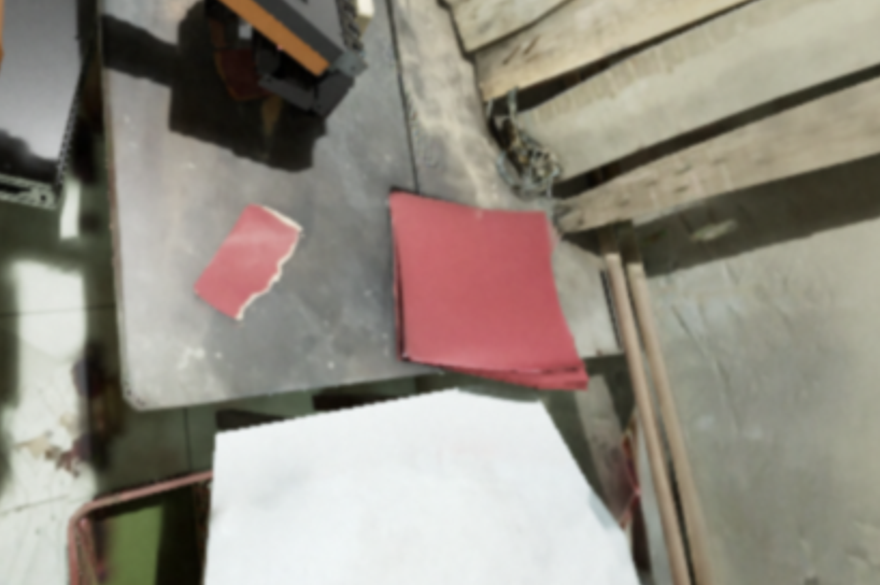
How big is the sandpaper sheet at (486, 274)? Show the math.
Real size ≈ 21.8 cm
Opposite edges: (481, 208), (495, 369)
Apparent size = √((495 − 481)² + (369 − 208)²) = 162 px
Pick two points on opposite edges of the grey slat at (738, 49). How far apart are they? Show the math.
Real size ≈ 11.3 cm
Opposite edges: (724, 15), (761, 105)
Apparent size = √((761 − 724)² + (105 − 15)²) = 97 px
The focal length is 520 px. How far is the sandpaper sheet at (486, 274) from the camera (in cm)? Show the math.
Distance from the camera = focal length × real size ÷ apparent size = 520 × 21.8 ÷ 162 = 70.0 cm
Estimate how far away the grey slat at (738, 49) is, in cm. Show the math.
Distance from the camera = focal length × real size ÷ apparent size = 520 × 11.3 ÷ 97 = 60.6 cm
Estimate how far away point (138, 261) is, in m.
0.493
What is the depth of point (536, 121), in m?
0.728
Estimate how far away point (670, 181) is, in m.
0.672
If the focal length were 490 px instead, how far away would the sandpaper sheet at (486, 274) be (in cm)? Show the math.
Distance from the camera = focal length × real size ÷ apparent size = 490 × 21.8 ÷ 162 = 65.9 cm
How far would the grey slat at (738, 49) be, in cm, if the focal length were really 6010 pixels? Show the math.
Distance from the camera = focal length × real size ÷ apparent size = 6010 × 11.3 ÷ 97 = 700.1 cm
